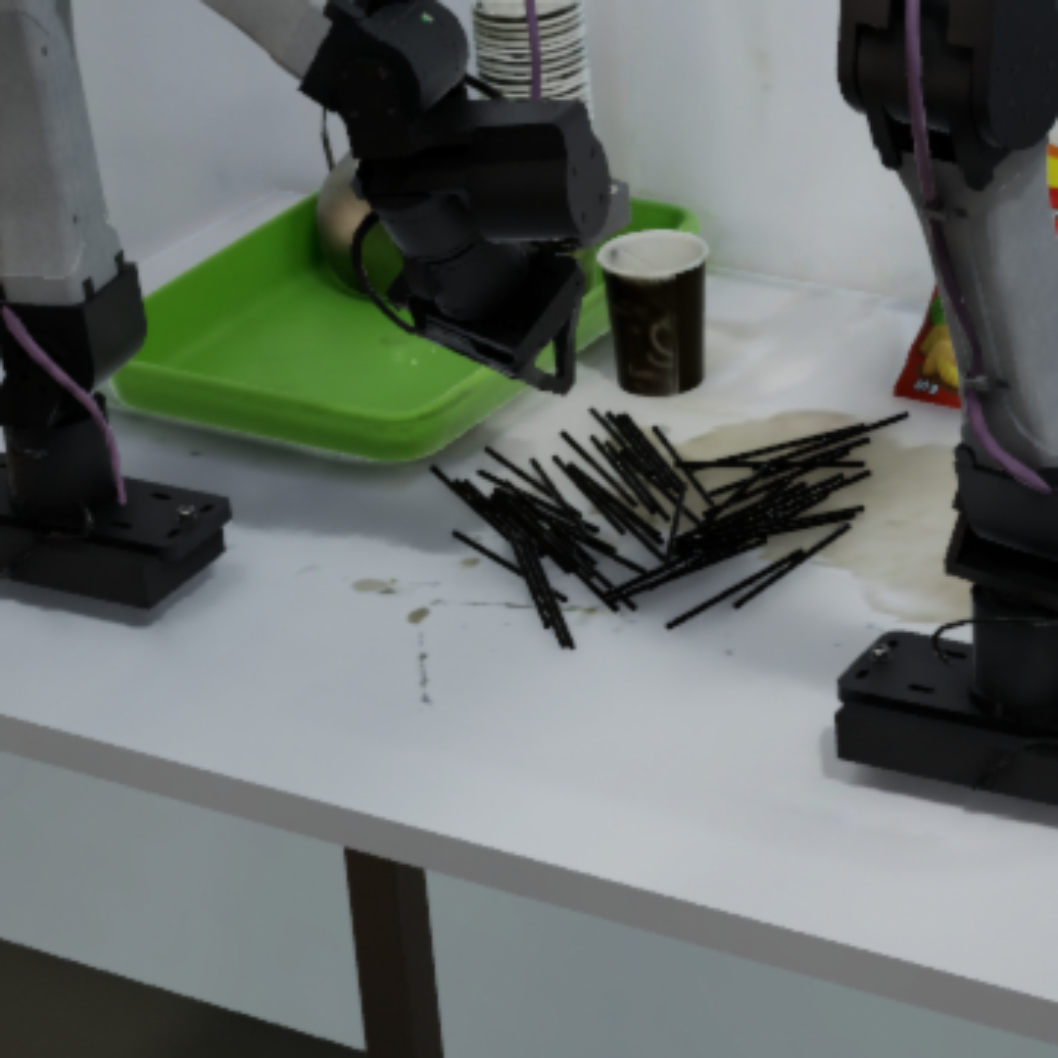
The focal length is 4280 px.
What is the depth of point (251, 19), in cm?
230.1
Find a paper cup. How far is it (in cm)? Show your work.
Location: (653, 360)
Edge pixels: (652, 229), (652, 396)
Size in pixels = 396 - 229 = 167 px
True size: about 10.8 cm
Depth = focal length * true size / size in pixels = 4280 * 10.8 / 167 = 276.8 cm
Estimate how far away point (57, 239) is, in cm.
242.5
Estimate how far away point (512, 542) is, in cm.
251.2
